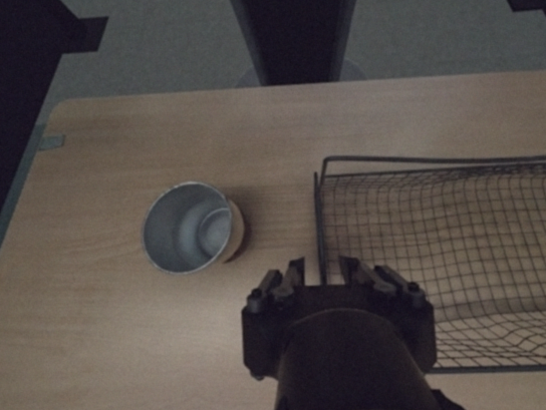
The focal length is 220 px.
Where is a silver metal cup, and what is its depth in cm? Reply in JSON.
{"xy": [189, 243], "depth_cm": 23.9}
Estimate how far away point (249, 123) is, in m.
0.307
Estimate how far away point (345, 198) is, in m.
0.267
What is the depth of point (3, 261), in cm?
26.4
